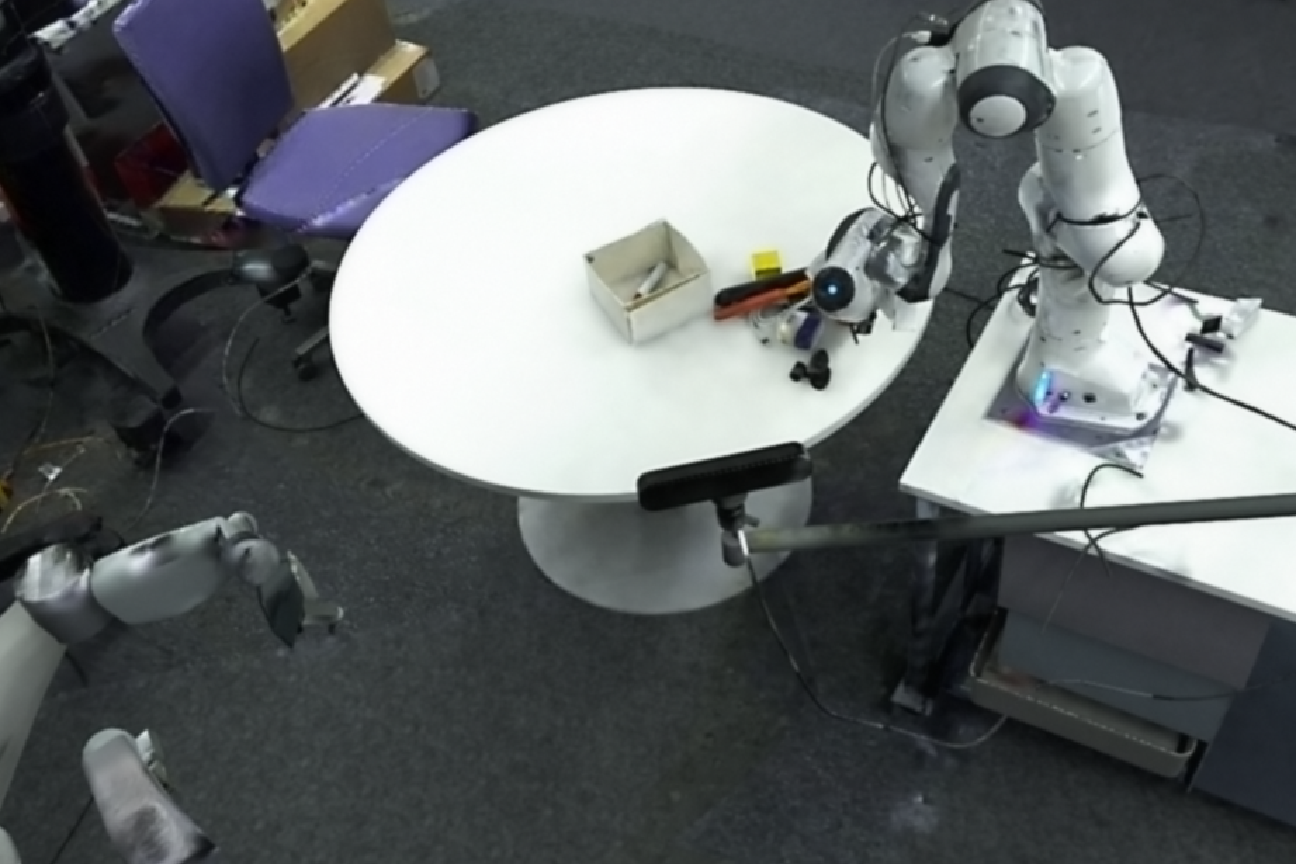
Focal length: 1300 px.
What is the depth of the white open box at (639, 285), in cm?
248.6
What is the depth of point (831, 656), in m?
2.75
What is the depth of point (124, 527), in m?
3.27
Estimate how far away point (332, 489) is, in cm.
326.8
